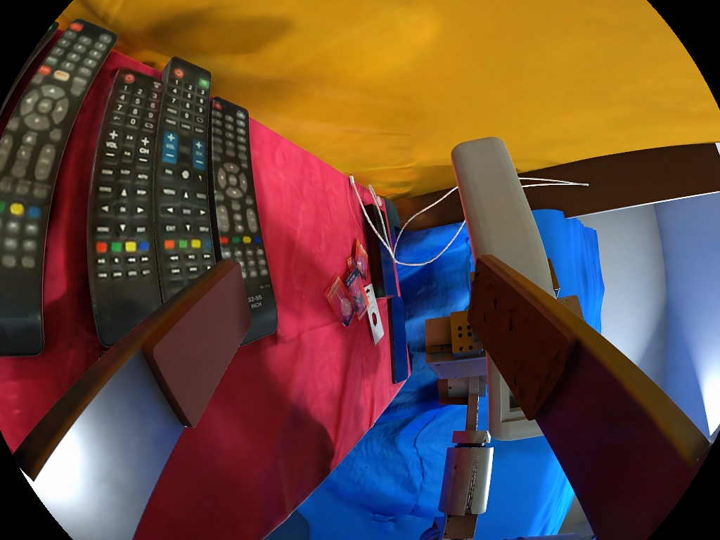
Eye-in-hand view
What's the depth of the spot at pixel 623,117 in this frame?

approximately 302 mm

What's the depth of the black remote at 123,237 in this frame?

approximately 105 mm

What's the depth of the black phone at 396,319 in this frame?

approximately 509 mm

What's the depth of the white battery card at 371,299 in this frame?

approximately 433 mm

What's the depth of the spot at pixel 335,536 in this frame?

approximately 931 mm

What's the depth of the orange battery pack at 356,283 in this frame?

approximately 381 mm

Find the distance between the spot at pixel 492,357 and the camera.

approximately 62 mm

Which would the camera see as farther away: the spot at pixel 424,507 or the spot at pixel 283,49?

the spot at pixel 424,507

